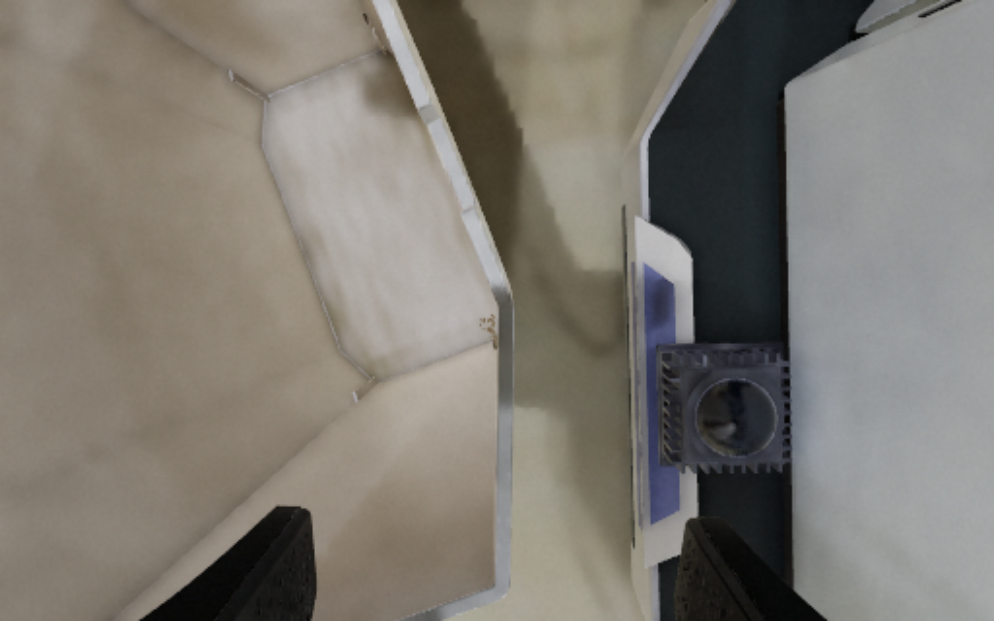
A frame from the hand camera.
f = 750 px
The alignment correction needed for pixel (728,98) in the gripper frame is 5.0 inches right and 2.0 inches up.
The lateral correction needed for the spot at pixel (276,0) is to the left.
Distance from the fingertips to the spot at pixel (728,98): 14.6 inches.
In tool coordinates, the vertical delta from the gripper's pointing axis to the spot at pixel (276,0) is 4.2 inches up.
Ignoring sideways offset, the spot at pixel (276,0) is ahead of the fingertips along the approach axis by 15.8 inches.
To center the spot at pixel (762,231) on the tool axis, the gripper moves 5.7 inches right and 0.8 inches down.
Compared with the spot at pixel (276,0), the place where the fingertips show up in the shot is lower.
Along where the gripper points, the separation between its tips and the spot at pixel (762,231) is 12.2 inches.
